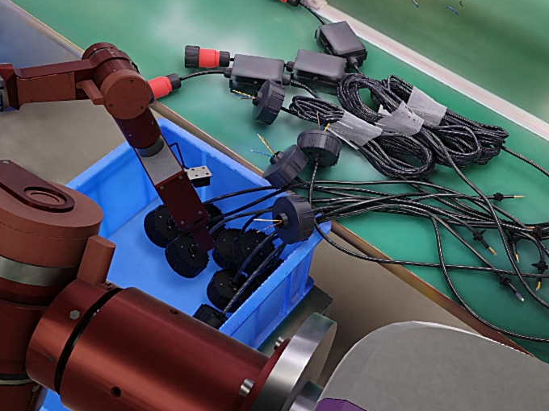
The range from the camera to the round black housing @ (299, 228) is 96 cm.
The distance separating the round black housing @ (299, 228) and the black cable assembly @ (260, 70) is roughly 34 cm.
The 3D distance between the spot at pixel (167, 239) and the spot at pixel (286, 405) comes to 77 cm.
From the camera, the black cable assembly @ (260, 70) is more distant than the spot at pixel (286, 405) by 78 cm.
